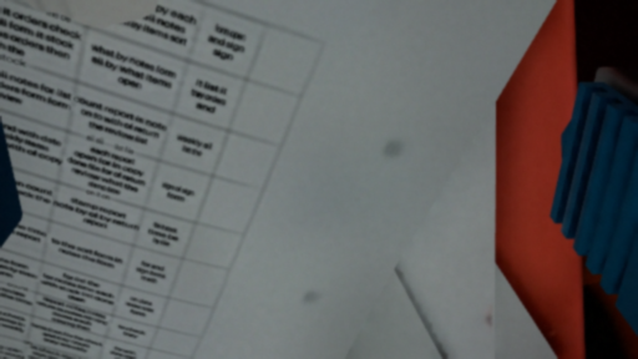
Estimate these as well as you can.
Operator: Estimate depth: the point at (282, 258). (Unit: inches)
Robot: 7.6 in.
Operator: Range to the point at (30, 344), in inches?
Robot: 8.5 in.
Operator: Please report the distance between the lens and the point at (567, 162). (Unit: inches)
Robot: 3.3 in.
Operator: If I'm looking through this camera, how far away is the point at (273, 145), in inches?
Robot: 6.6 in.
Operator: Which of the point at (352, 77) and the point at (34, 251) is the camera farther from?
Robot: The point at (34, 251).
Operator: depth of the point at (582, 3)
(Unit: inches)
Robot: 23.2 in.
